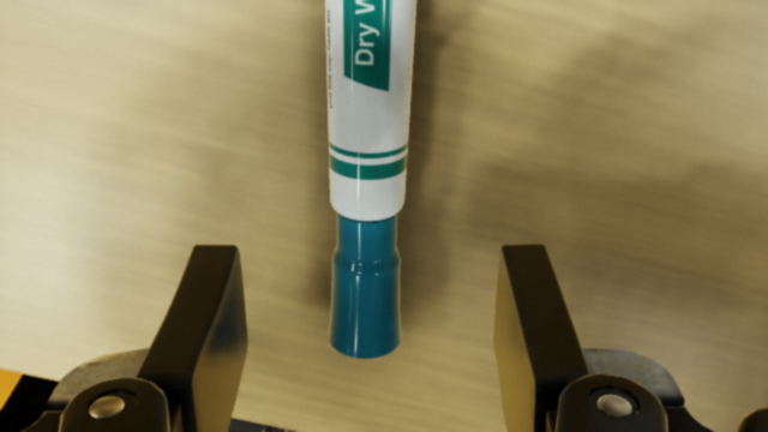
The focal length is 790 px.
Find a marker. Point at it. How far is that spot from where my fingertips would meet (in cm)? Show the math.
Where the fingertips would meet: pixel (370, 290), depth: about 13.8 cm
Marker: pixel (355, 31), depth: about 15.1 cm
Forward = object depth - fingertip depth = 15.1 - 13.8 = 1.3 cm
Right of the fingertips: about -0.3 cm
Down from the fingertips: about -4.8 cm
Straight-line distance = sqrt(forward^2 + right^2 + down^2) = sqrt(1.3^2 + (-0.3)^2 + (-4.8)^2) = 5.0 cm
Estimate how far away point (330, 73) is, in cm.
15.9
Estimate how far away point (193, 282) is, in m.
0.119
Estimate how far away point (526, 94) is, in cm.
17.6
